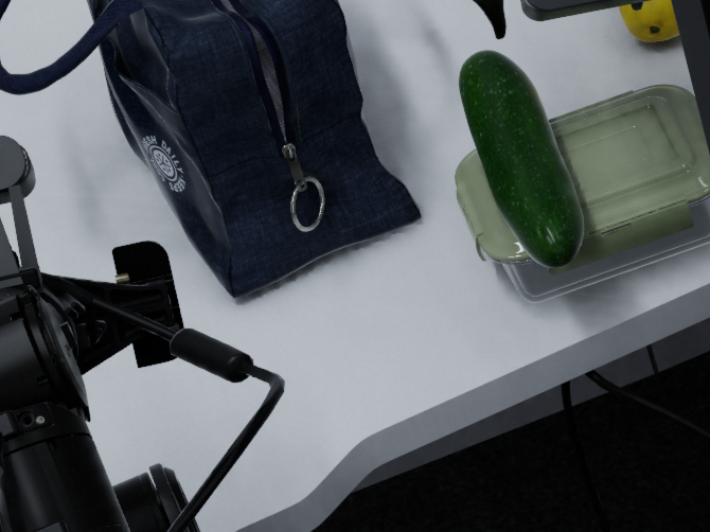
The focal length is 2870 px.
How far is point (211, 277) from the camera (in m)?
1.71
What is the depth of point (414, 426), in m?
1.58
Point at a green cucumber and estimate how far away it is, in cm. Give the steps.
Position in the image: (501, 119)
Edge pixels: (485, 172), (557, 145)
Apparent size = sqrt((557 - 485)^2 + (172 - 145)^2) = 77 px
True size ≈ 4.2 cm
Distance from the camera = focal length * true size / apparent size = 2870 * 4.2 / 77 = 156.5 cm
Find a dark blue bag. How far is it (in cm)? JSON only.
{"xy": [227, 69], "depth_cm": 158.0}
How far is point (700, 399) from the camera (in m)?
2.49
